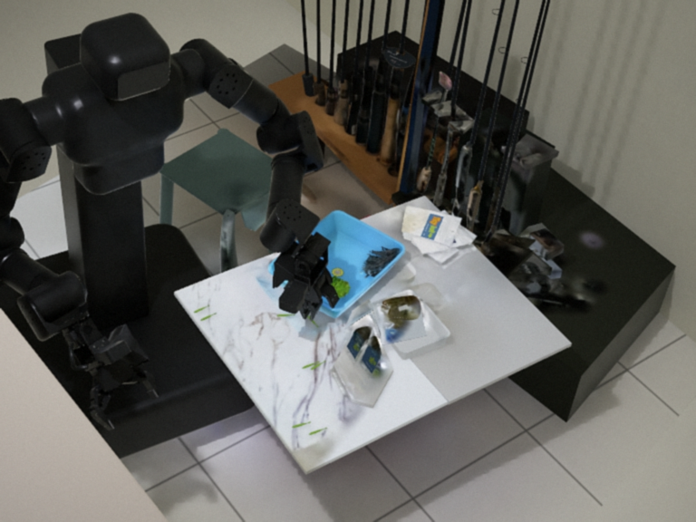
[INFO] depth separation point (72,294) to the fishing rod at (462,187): 0.71 m.
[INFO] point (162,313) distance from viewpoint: 3.18 m.
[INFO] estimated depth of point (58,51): 2.62 m.
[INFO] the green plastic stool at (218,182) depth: 3.50 m.
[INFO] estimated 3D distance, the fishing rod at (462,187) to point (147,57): 1.09 m.
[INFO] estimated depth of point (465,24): 2.91 m.
